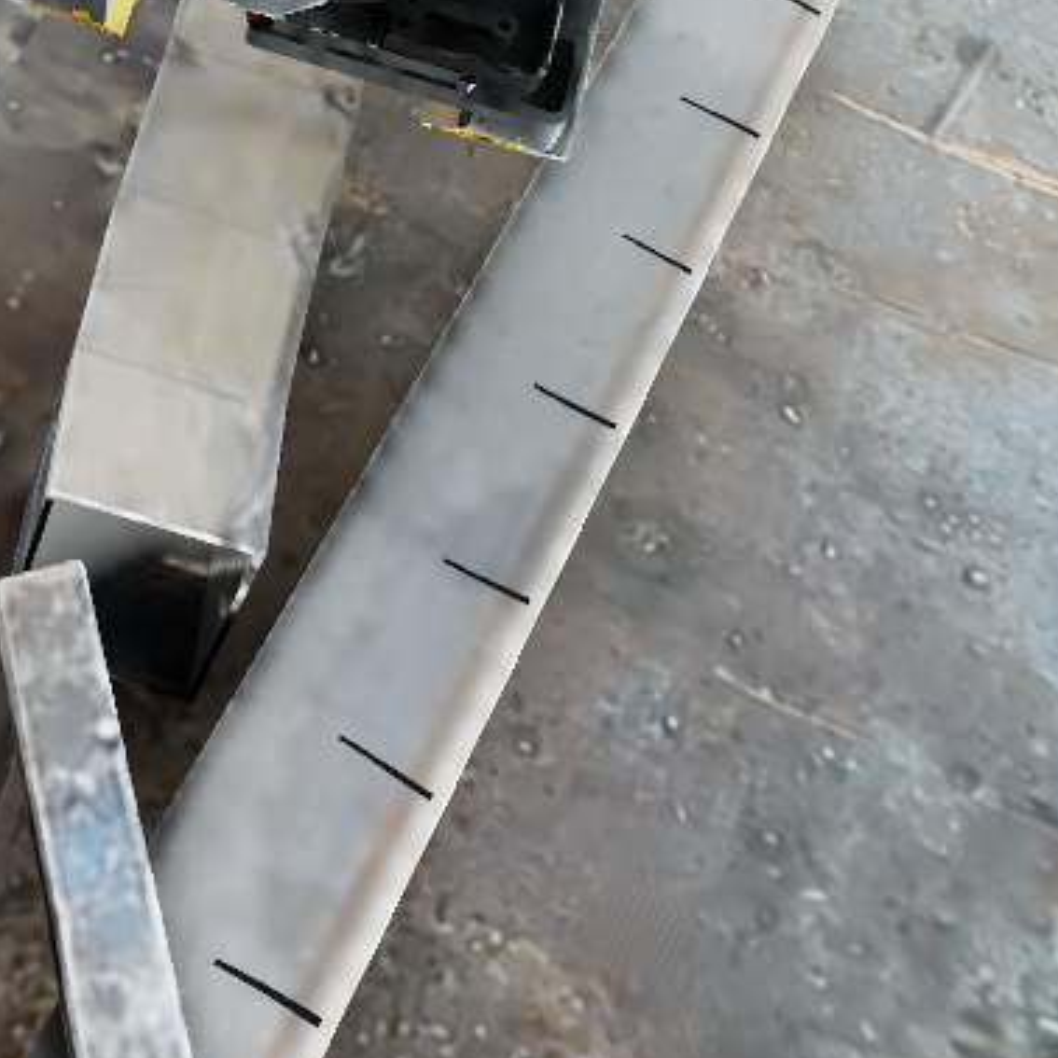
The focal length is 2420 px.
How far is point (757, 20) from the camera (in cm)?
63.7
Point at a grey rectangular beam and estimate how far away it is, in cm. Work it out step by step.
Location: (477, 516)
Edge pixels: (358, 483), (553, 579)
Span in pixels = √((553 − 358)² + (579 − 483)²) = 217 px
True span ≈ 4.6 cm
Distance from the camera = focal length × true span ÷ span in pixels = 2420 × 4.6 ÷ 217 = 51.3 cm
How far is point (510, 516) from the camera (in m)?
0.524
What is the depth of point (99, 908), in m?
0.441
